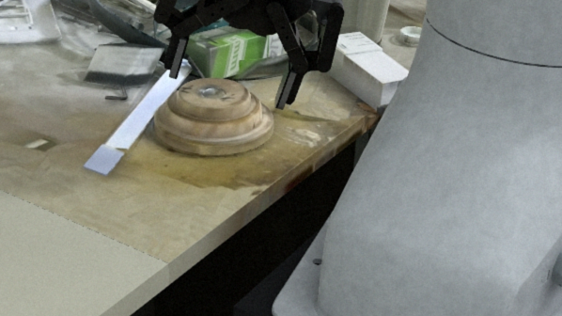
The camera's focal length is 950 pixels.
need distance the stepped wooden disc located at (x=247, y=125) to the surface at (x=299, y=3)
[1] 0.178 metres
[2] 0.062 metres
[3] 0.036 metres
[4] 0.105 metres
[4] 0.105 metres
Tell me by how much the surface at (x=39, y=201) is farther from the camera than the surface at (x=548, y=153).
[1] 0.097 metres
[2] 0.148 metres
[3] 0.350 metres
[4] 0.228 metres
[4] 0.228 metres
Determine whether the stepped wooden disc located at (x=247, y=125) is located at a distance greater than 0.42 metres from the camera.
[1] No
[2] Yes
[2] Yes
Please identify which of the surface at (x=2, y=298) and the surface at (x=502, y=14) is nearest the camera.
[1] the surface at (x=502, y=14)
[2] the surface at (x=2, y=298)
[1] the surface at (x=502, y=14)
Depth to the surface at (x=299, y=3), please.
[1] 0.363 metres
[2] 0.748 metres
[2] 0.748 metres
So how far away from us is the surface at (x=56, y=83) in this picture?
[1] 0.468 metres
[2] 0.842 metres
[2] 0.842 metres
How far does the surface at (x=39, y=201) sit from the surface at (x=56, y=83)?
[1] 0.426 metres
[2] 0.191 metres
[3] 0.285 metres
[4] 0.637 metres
[2] 0.191 metres
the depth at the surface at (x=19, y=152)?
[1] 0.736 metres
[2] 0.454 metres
[1] 0.736 metres
